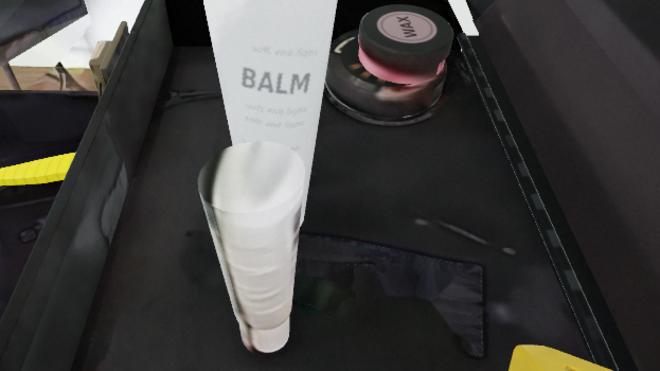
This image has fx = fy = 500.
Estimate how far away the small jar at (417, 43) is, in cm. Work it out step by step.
Actual size: about 5.9 cm
Edges: (359, 43), (452, 43)
Size in the image = 452 - 359 = 93 px
Distance = focal length * actual size / size in the image = 500 * 5.9 / 93 = 31.7 cm
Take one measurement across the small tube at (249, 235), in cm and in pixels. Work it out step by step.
Actual size: about 2.9 cm
Edges: (210, 232), (297, 240)
Size in the image = sqrt((297 - 210)^2 + (240 - 232)^2) = 87 px
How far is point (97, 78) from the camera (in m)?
0.30
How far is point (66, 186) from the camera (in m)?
0.21
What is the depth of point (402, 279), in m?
0.24
